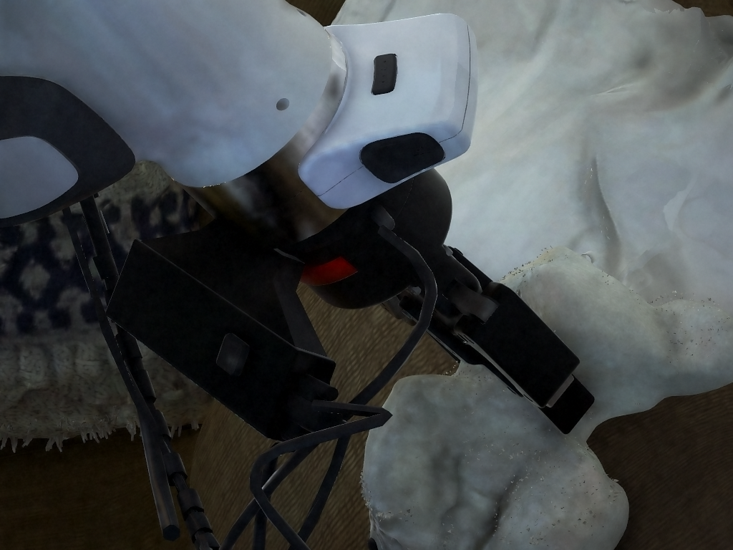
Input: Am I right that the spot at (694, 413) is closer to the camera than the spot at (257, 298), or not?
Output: No.
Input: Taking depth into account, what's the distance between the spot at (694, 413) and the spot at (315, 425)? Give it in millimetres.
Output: Straight line: 267 millimeters.
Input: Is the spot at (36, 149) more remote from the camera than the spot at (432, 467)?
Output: No.
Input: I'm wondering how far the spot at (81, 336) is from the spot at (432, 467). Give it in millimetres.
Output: About 552 millimeters apart.
